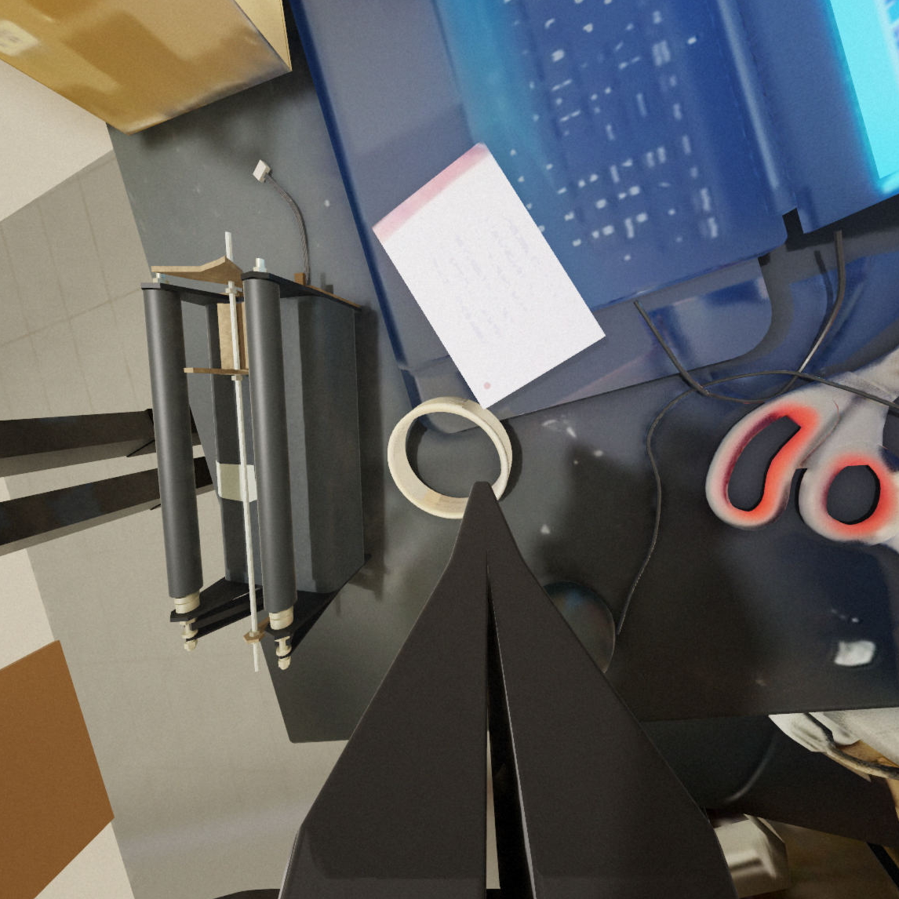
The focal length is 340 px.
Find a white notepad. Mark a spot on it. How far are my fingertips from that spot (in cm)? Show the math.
Where the fingertips would meet: pixel (481, 496), depth ≈ 10.7 cm
White notepad: pixel (482, 324), depth ≈ 21.1 cm
Ahead = object depth − fingertip depth = 21.1 − 10.7 = 10.4 cm
Right of the fingertips ≈ 0.5 cm
Down from the fingertips ≈ -7.9 cm
Straight-line distance = √(ahead² + right² + down²) = √(10.4² + 0.5² + (-7.9)²) = 13.1 cm
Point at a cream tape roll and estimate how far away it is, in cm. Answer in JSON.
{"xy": [409, 489], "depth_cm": 25.2}
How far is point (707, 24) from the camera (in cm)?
18.1
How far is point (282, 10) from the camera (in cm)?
26.5
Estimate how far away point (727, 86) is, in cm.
18.1
